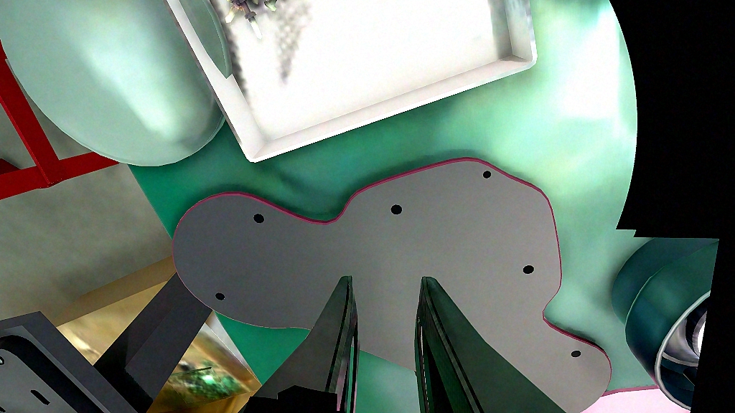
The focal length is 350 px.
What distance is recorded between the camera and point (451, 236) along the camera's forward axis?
0.171 metres

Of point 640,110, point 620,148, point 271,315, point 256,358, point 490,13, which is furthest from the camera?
point 256,358

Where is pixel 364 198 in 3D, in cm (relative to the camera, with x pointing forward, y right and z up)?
(16.6, -0.1, 0.4)

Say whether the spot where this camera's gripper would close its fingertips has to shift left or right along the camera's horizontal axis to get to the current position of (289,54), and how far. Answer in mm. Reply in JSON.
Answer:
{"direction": "left", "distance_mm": 37}

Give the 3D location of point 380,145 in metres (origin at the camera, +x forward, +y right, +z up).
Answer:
(0.159, 0.006, 0.027)

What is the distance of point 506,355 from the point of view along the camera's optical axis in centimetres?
20.5

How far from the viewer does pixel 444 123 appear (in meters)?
0.152

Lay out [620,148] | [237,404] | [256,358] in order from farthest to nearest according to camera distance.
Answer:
[237,404] > [256,358] > [620,148]

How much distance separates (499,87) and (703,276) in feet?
0.349

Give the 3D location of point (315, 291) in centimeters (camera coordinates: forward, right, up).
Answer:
(19.4, -2.8, -4.7)

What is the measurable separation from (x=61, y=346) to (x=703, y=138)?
1.036 feet

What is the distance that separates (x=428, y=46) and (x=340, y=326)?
0.109m

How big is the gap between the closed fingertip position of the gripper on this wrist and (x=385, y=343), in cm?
11.0

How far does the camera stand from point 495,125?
151 mm

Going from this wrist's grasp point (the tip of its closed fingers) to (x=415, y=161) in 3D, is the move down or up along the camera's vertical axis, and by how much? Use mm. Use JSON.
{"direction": "up", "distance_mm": 48}

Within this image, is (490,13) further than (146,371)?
No

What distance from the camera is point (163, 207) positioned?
0.602 feet

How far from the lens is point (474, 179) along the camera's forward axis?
157 mm

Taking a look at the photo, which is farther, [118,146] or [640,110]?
[118,146]

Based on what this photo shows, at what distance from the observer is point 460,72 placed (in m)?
0.140

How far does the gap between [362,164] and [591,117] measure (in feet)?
0.320

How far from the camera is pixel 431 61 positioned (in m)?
0.139

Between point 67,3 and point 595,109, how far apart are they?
20.3 centimetres

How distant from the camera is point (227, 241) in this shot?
18.4cm

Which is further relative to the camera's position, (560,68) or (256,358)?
(256,358)

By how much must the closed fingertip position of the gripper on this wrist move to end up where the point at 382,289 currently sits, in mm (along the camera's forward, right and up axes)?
(78, 2, -17)
